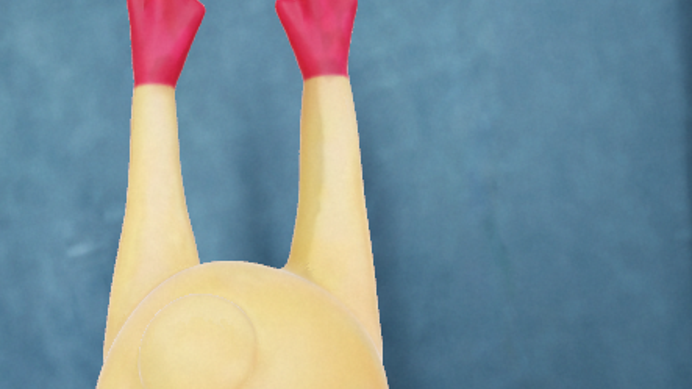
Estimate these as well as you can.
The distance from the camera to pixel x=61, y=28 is 27.8 cm.
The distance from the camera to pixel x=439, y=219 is 30.5 cm.
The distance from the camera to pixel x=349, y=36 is 17.6 cm.
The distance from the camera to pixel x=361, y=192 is 17.7 cm.
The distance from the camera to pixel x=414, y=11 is 30.1 cm.
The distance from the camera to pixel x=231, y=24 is 28.9 cm.
